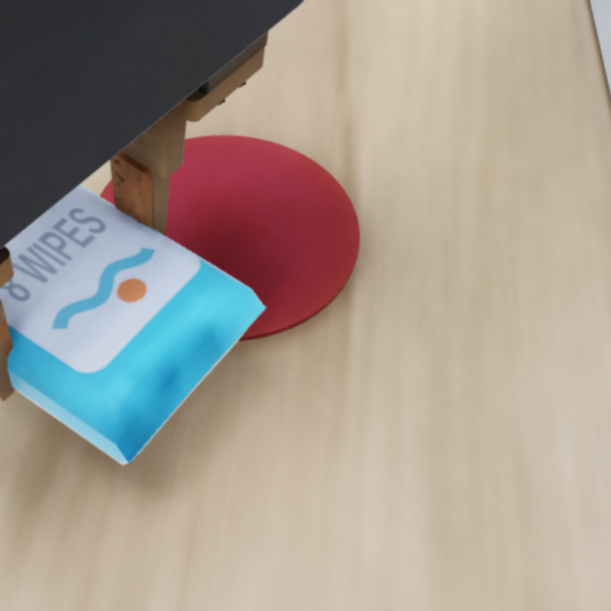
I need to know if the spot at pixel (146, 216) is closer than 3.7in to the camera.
nope
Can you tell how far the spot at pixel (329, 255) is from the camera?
approximately 11.3in
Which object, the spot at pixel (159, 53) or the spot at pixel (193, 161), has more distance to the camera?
the spot at pixel (193, 161)
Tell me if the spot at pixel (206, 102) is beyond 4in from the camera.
yep
